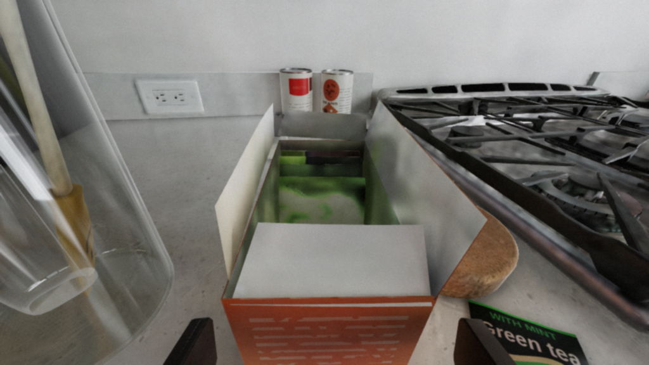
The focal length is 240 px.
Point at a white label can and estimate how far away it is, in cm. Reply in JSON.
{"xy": [339, 86], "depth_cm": 52.3}
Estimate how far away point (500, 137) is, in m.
0.39
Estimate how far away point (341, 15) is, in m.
0.56
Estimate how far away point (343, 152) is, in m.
0.19
